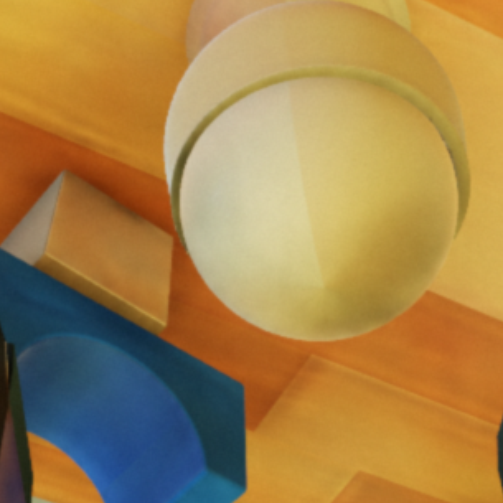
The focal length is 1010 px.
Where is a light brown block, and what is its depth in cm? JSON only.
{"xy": [114, 243], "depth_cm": 20.7}
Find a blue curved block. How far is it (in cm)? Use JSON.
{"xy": [193, 418], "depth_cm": 18.9}
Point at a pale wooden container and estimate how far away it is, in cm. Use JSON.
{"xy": [355, 23], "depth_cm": 14.8}
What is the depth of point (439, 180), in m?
0.137
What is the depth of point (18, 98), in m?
0.206
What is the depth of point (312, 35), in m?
0.145
